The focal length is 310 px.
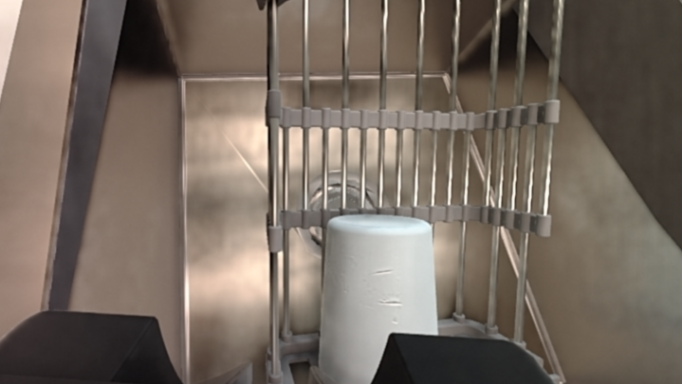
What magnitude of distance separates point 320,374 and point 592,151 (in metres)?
0.31

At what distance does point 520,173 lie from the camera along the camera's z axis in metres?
0.37

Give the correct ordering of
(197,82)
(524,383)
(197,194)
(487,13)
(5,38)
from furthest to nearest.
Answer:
1. (487,13)
2. (197,82)
3. (197,194)
4. (5,38)
5. (524,383)

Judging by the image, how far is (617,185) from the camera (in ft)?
0.96

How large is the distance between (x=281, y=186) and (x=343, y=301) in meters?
0.16

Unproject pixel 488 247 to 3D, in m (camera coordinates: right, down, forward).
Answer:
(0.153, 0.062, 0.379)

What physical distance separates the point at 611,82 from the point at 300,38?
275 millimetres

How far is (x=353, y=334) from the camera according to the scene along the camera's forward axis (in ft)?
0.68

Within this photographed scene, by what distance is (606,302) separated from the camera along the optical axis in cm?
30.9

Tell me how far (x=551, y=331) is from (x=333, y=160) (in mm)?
279

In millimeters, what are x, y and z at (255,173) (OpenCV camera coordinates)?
(-98, -20, 324)

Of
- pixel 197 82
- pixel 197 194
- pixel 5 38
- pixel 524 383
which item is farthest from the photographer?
pixel 197 82

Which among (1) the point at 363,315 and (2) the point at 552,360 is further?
(2) the point at 552,360

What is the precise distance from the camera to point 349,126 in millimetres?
266

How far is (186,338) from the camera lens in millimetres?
252

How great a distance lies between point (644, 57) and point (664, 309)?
0.19 m

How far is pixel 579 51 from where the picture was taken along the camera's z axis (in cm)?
30.9

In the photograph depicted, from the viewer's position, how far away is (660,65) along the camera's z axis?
10.35 inches

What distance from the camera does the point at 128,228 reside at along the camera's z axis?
5.94 inches

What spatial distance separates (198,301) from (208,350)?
0.140 feet

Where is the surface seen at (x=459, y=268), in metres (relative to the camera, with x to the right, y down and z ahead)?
(0.106, 0.074, 0.323)

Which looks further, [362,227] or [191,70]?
[191,70]
